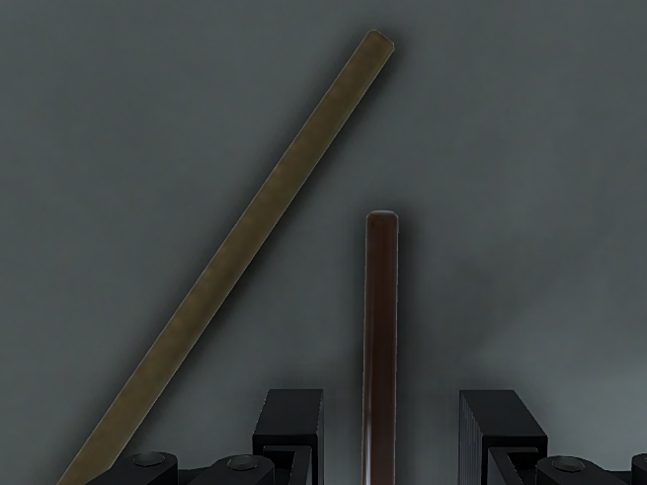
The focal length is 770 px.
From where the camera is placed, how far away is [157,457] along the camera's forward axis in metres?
0.08

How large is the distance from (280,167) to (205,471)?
1.67 inches

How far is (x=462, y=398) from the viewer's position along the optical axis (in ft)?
0.35

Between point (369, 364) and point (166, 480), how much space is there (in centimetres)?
3.9

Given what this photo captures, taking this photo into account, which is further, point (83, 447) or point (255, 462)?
point (83, 447)

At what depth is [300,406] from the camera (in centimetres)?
10.3

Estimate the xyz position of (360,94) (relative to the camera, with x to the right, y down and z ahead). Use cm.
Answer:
(0.5, -2.0, 10.2)

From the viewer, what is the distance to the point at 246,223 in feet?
0.35

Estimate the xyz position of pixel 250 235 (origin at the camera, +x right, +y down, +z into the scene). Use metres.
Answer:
(-0.010, -0.001, 0.107)

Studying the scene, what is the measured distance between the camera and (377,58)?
0.329ft

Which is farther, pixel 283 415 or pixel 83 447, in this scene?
pixel 83 447

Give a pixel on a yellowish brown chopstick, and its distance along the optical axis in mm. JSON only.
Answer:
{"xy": [151, 374], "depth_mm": 114}

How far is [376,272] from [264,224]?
1.7cm

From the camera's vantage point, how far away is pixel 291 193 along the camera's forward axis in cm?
10.6

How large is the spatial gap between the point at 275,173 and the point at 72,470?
57 millimetres

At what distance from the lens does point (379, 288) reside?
0.11m

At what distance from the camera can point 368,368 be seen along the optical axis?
0.369 ft
